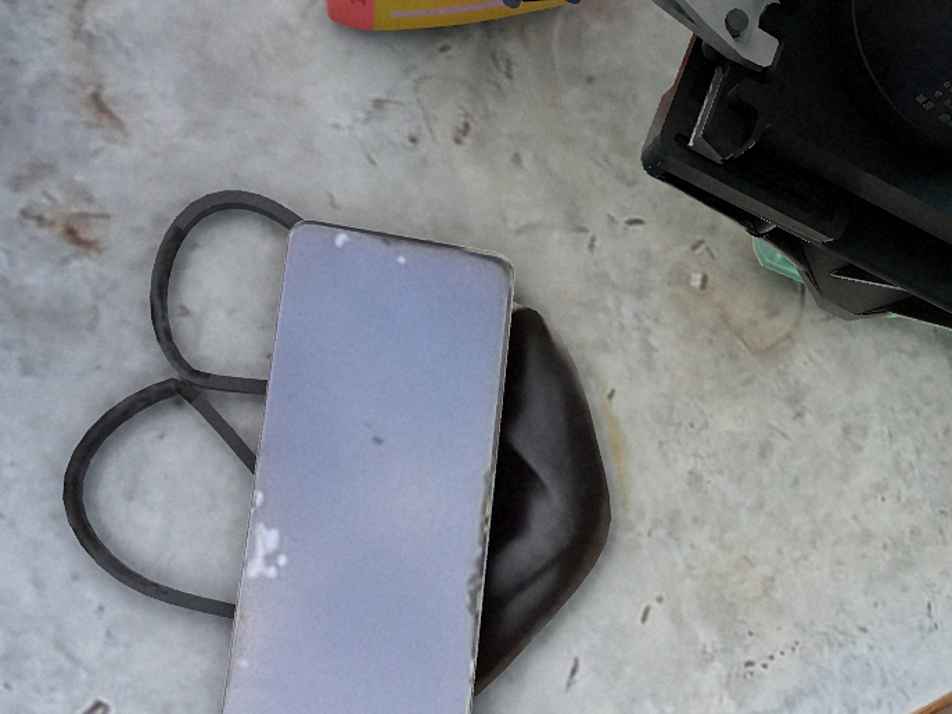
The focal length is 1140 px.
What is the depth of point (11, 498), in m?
0.346
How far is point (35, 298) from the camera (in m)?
0.357
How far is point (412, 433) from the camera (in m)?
0.348
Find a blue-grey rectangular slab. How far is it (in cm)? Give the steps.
Position in the image: (412, 467)
Endpoints: (251, 500), (489, 528)
Apparent size = √((489 - 251)² + (528 - 500)²) = 240 px
Real size ≈ 7.1 cm
Depth = focal length · real size / apparent size = 1140 · 7.1 / 240 = 33.7 cm
